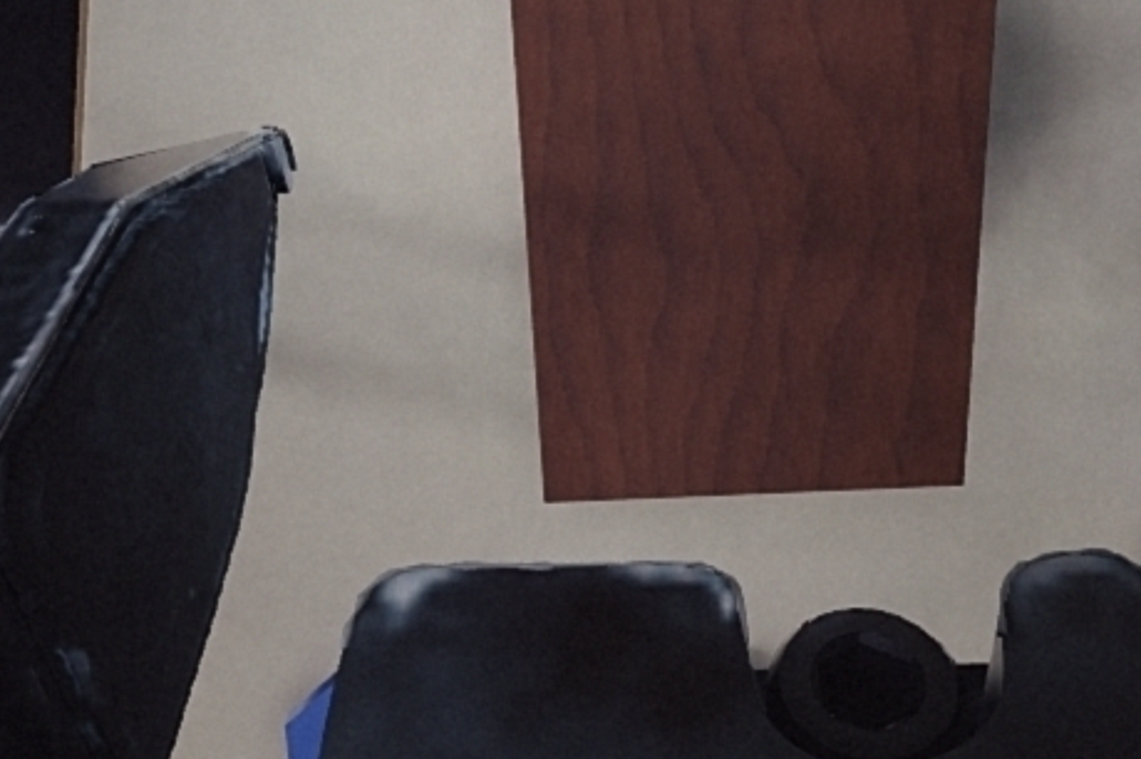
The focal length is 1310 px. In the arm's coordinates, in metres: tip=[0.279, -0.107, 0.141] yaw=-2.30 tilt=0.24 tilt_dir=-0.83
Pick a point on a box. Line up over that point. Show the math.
Box: pixel (725, 142)
Going straight down, the gripper lands at: (738, 33)
Offset right in the picture ≈ -0.001 m
Offset up in the picture ≈ -0.013 m
Picture right, in the arm's axes = (cos(yaw), sin(yaw)) = (cos(-2.30), sin(-2.30)) = (-0.666, -0.746)
Picture up, in the arm's axes = (-sin(yaw), cos(yaw)) = (0.746, -0.666)
Move = offset right * picture right + offset up * picture up = -0.001 * (-0.666, -0.746) + (-0.013) * (0.746, -0.666) = (-0.009, 0.009) m
New position = tip + move = (0.279, -0.107) + (-0.009, 0.009) = (0.270, -0.098) m
Length of the move = sqrt((-0.009)^2 + 0.009^2) = 0.013 m
Lined up already (within 0.02 m)? 0.013 < 0.02, so yes
